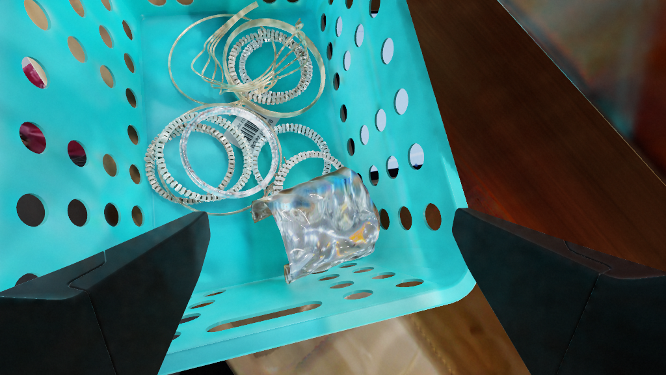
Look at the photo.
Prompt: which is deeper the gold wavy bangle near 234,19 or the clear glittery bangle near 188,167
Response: the gold wavy bangle

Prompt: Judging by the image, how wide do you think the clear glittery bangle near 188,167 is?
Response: approximately 6.8 centimetres

